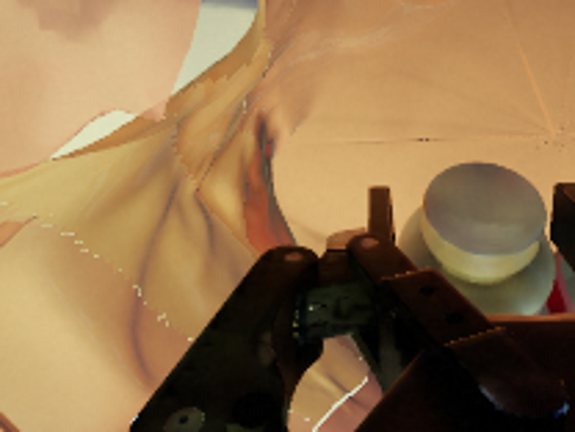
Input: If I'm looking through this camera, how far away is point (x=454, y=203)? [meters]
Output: around 0.152 m
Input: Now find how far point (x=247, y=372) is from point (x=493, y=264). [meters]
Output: around 0.089 m
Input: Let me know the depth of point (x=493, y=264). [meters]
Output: around 0.141 m
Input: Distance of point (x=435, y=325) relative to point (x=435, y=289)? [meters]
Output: around 0.011 m
